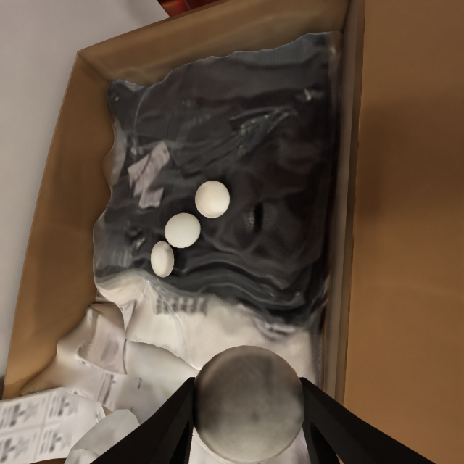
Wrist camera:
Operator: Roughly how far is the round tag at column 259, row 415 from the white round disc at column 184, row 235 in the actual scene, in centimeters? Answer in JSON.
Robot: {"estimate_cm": 19.6}
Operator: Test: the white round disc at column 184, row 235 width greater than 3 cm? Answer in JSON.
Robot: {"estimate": true}
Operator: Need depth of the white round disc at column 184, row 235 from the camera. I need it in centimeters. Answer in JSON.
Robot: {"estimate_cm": 25.1}
